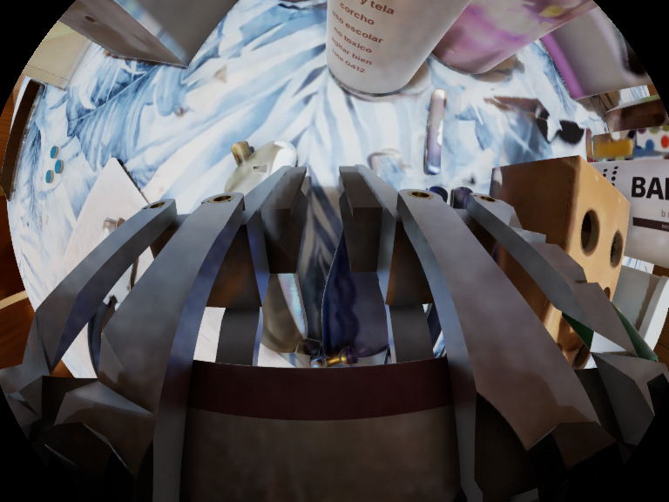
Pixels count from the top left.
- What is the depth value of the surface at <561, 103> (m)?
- I'd say 0.135 meters.
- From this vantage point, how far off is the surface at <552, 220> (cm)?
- Its depth is about 8.9 centimeters.
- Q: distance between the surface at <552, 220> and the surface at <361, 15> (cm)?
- Looks like 12.6 centimeters.
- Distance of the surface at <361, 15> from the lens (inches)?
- Close to 2.5 inches.
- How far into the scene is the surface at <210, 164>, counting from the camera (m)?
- About 0.138 meters from the camera.
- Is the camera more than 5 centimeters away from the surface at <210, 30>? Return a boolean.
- True
